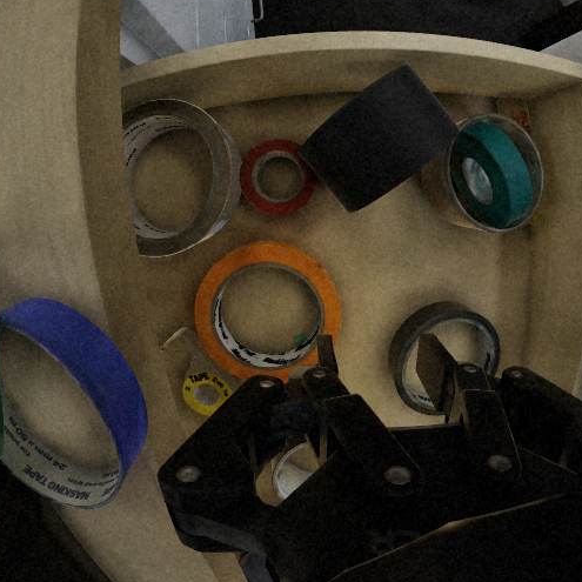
**Question:** Need depth of the small red tape at (253, 189) from the camera.
**Answer:** The small red tape at (253, 189) sits about 0.23 m away.

**Question:** Determine whether the orange masking tape at (306, 269) is positioned at a distance of less than 0.4 m from the camera.
**Answer:** Yes

**Question:** What's the distance between the blue tape at (40, 465) and the orange masking tape at (306, 269)?
**Answer:** Just about 0.20 m.

**Question:** Compute the depth of the clear tape at (158, 112) in camera coordinates.
**Answer:** Maybe 0.19 m.

**Question:** What's the distance from my viewpoint to the blue tape at (40, 465)?
**Answer:** The blue tape at (40, 465) sits about 0.12 m away.

